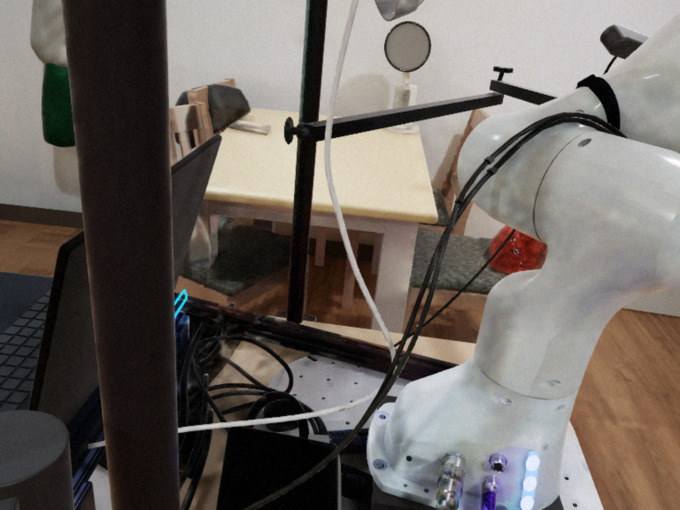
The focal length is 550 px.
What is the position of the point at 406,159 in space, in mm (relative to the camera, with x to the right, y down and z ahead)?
(246, -350, 2040)

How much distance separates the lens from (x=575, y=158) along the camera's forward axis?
458 mm

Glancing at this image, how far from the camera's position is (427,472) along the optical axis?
0.59m

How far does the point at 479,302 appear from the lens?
179.7cm

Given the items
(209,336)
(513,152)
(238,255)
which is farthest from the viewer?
(238,255)

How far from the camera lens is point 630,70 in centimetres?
49.4

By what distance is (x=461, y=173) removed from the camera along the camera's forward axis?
1.837 feet

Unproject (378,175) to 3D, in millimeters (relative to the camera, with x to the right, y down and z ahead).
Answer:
(127, -261, 1824)

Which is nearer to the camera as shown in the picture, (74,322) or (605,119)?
(74,322)

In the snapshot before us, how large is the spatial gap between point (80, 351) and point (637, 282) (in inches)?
18.99

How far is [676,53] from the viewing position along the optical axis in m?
0.48

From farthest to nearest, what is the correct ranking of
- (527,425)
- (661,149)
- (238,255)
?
(238,255) > (527,425) > (661,149)

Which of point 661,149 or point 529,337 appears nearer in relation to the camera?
point 661,149

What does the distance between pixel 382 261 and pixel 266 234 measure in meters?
0.53

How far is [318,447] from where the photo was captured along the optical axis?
0.62 meters

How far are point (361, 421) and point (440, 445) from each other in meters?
0.14

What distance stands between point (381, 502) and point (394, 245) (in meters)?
1.10

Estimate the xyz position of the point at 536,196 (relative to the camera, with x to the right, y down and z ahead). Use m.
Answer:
(0.169, -0.051, 0.478)

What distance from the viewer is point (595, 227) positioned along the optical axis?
1.428 ft

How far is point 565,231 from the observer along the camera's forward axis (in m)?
0.46

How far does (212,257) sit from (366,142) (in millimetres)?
839

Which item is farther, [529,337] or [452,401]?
[452,401]

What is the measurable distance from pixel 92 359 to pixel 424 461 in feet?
1.18
